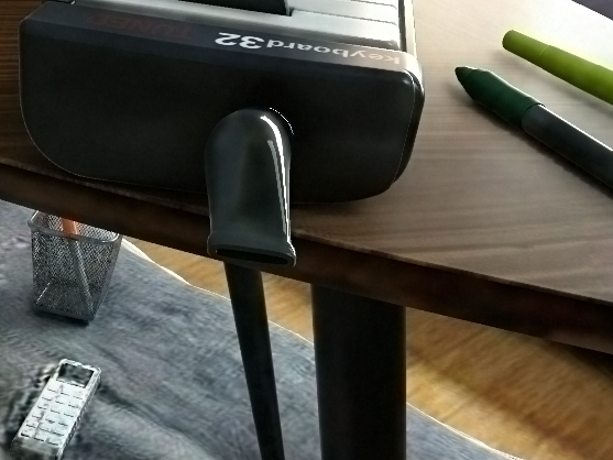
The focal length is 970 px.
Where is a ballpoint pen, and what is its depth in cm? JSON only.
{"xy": [496, 97], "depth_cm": 31.7}
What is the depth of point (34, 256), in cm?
107.2
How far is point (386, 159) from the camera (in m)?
0.234
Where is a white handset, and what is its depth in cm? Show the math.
Pixel: (84, 380)
Opposite edges: (35, 402), (78, 425)
Span in pixels = sqrt((78 - 35)^2 + (425 - 402)^2) = 49 px
True span: about 4.6 cm
Depth = focal length * true span / span in pixels = 970 * 4.6 / 49 = 91.1 cm
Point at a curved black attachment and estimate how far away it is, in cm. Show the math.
Pixel: (260, 165)
Opposite edges: (207, 188), (289, 187)
Span in pixels = sqrt((289 - 207)^2 + (188 - 187)^2) = 82 px
True span: about 1.6 cm
Depth = focal length * true span / span in pixels = 970 * 1.6 / 82 = 18.9 cm
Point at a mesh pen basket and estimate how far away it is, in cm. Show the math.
Pixel: (45, 298)
Opposite edges: (32, 258), (109, 280)
Span in pixels = sqrt((109 - 32)^2 + (280 - 258)^2) = 80 px
True span: about 9.1 cm
Depth = focal length * true span / span in pixels = 970 * 9.1 / 80 = 110.3 cm
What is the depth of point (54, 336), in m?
1.056
